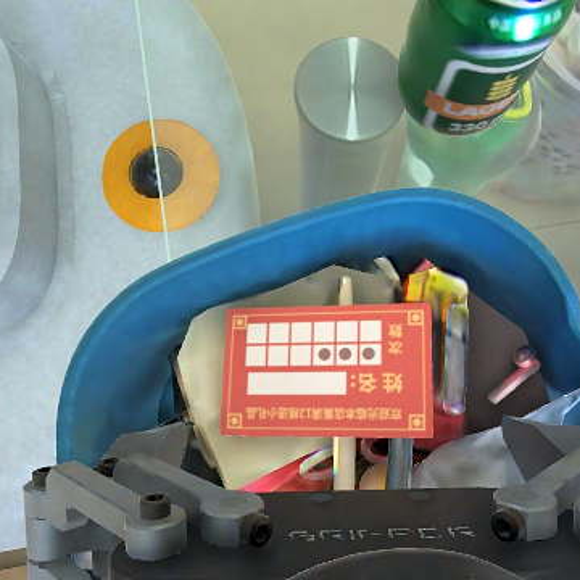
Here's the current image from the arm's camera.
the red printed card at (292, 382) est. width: 5.5 centimetres
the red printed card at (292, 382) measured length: 8.8 centimetres
